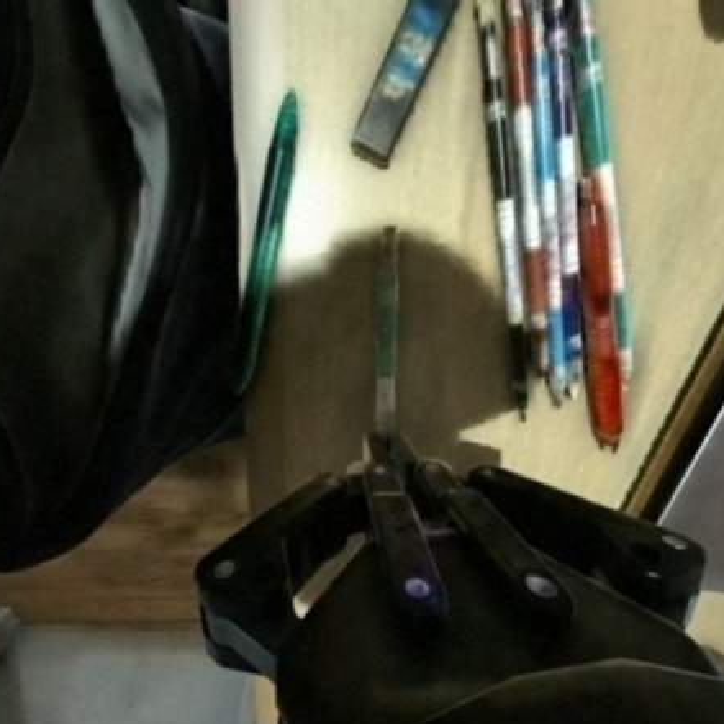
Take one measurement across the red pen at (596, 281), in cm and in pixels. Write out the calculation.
Physical span ≈ 15.1 cm
Endpoints: (587, 176), (611, 453)
Span in the image = √((611 - 587)² + (453 - 176)²) = 278 px
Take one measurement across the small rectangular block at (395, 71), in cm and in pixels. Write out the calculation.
Physical span ≈ 1.9 cm
Endpoints: (381, 65), (422, 83)
Span in the image = √((422 - 381)² + (83 - 65)²) = 45 px
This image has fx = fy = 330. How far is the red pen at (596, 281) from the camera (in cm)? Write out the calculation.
Distance from the camera = focal length × physical span / span in the image = 330 × 15.1 / 278 = 17.9 cm
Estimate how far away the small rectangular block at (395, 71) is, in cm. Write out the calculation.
Distance from the camera = focal length × physical span / span in the image = 330 × 1.9 / 45 = 13.9 cm
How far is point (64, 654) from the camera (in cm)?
111.8
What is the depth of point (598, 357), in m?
0.18
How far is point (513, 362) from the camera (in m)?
0.18
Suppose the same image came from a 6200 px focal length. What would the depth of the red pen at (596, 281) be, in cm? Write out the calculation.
Distance from the camera = focal length × physical span / span in the image = 6200 × 15.1 / 278 = 336.8 cm
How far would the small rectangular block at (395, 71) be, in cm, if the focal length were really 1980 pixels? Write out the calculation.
Distance from the camera = focal length × physical span / span in the image = 1980 × 1.9 / 45 = 83.6 cm
